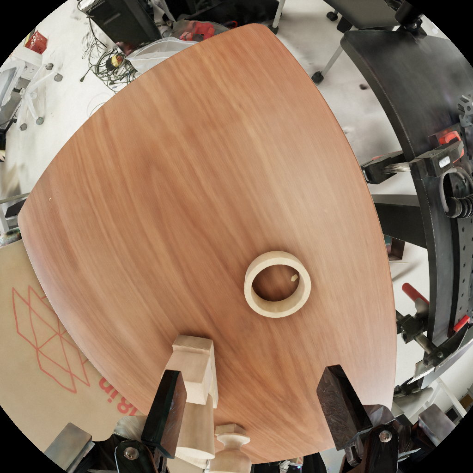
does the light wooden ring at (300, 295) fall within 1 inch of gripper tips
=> No
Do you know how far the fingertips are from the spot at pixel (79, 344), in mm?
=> 229 millimetres
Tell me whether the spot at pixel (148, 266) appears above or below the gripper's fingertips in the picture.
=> Above
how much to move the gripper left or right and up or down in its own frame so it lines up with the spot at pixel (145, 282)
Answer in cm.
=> Left: 7.6 centimetres and up: 1.9 centimetres
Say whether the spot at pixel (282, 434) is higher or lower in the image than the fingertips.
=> Lower
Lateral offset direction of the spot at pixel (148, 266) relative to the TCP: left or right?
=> Left
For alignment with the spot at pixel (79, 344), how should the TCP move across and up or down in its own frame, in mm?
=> Left: 201 millimetres and down: 83 millimetres
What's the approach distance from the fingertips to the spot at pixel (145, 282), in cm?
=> 6.4 centimetres
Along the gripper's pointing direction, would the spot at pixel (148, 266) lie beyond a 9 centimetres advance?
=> No
